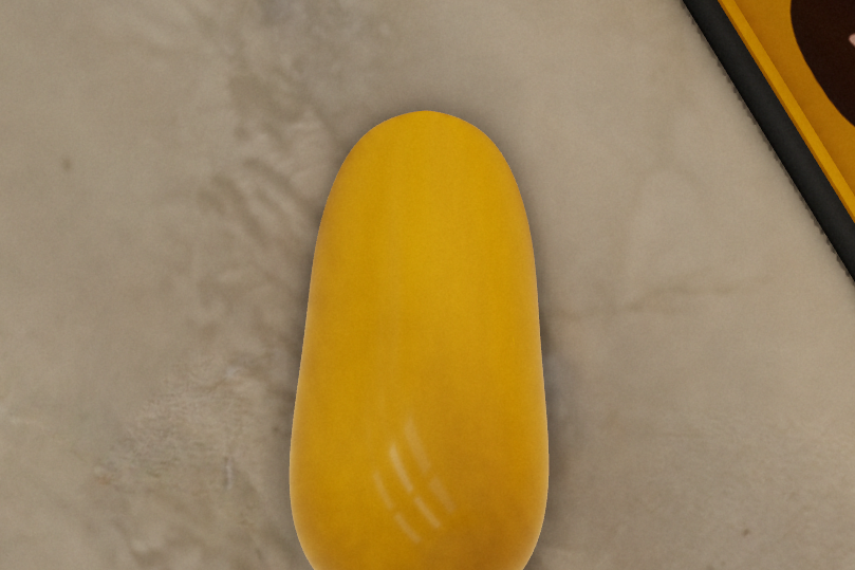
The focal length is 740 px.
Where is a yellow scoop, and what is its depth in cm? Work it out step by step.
Pixel: (446, 304)
Opposite edges: (294, 526), (541, 526)
Apparent size = 541 - 294 = 247 px
True size ≈ 5.1 cm
Depth = focal length · true size / apparent size = 740 · 5.1 / 247 = 15.3 cm
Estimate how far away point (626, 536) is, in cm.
18.4
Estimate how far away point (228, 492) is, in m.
0.185
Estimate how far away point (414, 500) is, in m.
0.138
